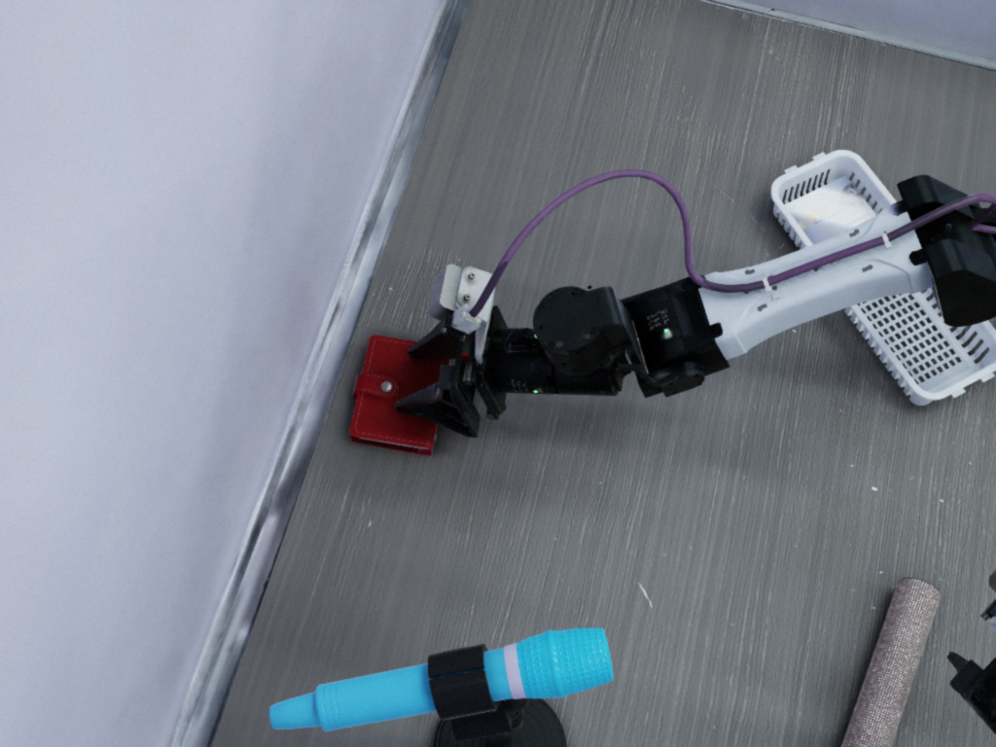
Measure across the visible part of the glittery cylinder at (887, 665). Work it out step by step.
Physical size ≈ 3.8 cm
Edge pixels: (871, 660), (915, 674)
Apparent size = sqrt((915 - 871)^2 + (674 - 660)^2) = 46 px
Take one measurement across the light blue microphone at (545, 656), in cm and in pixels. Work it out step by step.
Physical size ≈ 4.4 cm
Edge pixels: (540, 634), (556, 698)
Apparent size = sqrt((556 - 540)^2 + (698 - 634)^2) = 66 px
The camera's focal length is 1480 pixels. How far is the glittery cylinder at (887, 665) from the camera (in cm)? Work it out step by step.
Distance from the camera = focal length * physical size / apparent size = 1480 * 3.8 / 46 = 122.3 cm
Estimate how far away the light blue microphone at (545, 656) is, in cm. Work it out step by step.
Distance from the camera = focal length * physical size / apparent size = 1480 * 4.4 / 66 = 98.7 cm
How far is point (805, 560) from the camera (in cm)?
133.1
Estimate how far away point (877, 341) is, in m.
1.384
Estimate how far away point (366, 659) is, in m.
1.274
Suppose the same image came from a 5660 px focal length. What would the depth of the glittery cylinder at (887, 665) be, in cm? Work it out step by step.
Distance from the camera = focal length * physical size / apparent size = 5660 * 3.8 / 46 = 467.6 cm
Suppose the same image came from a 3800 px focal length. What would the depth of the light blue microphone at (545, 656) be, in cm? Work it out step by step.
Distance from the camera = focal length * physical size / apparent size = 3800 * 4.4 / 66 = 253.3 cm
